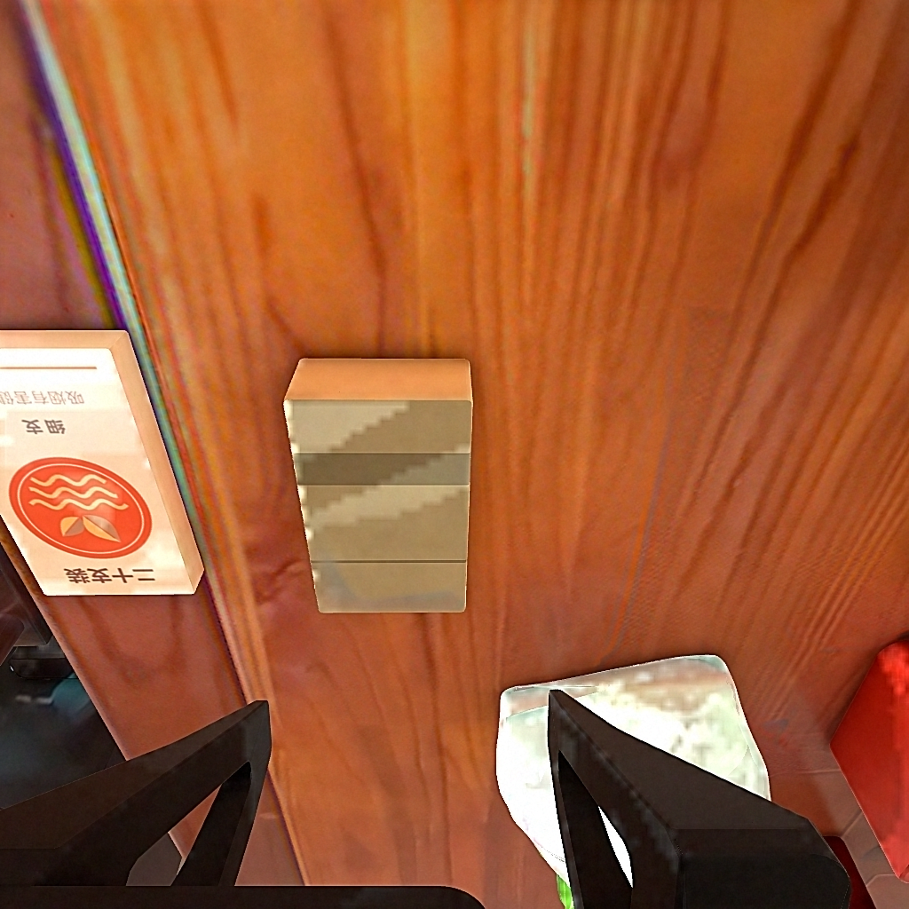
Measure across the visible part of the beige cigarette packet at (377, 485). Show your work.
Real span ≈ 5.1 cm
Edges: (297, 485), (469, 485)
Span in the image = 469 − 297 = 172 px
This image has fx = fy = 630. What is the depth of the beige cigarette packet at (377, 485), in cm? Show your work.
Distance from the camera = focal length × real span ÷ span in the image = 630 × 5.1 ÷ 172 = 18.7 cm
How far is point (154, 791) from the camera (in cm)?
9.6
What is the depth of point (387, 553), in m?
0.20
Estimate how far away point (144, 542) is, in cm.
21.5
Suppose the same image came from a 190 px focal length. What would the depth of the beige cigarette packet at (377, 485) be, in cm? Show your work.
Distance from the camera = focal length × real span ÷ span in the image = 190 × 5.1 ÷ 172 = 5.6 cm
